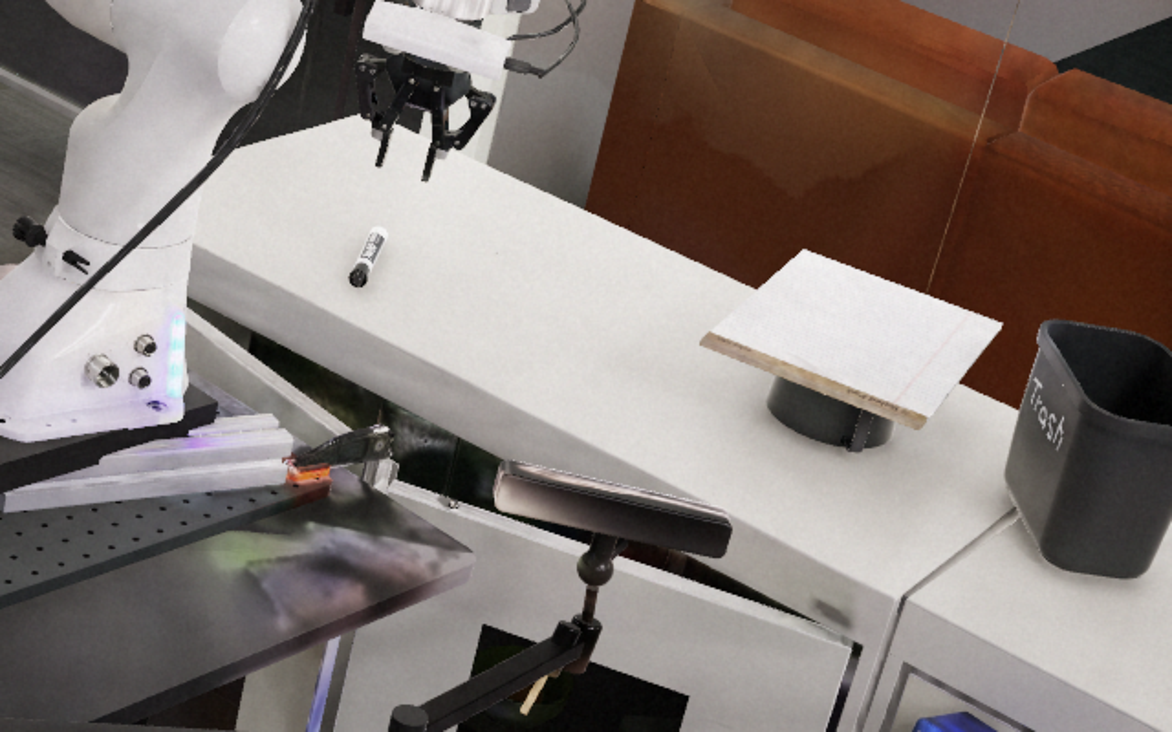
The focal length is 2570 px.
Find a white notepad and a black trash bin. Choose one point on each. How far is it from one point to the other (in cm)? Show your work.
White notepad: pixel (799, 339), depth ≈ 238.6 cm
Black trash bin: pixel (1105, 423), depth ≈ 220.6 cm
Gap in the image plane ≈ 25.9 cm
Depth gap = 238.6 - 220.6 = 18.0 cm
Total distance = √(gap in the image plane² + depth gap²) = √(25.9² + 18.0²) = 31.5 cm
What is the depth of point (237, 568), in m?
2.052
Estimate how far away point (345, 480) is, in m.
2.220
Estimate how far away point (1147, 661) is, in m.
2.182
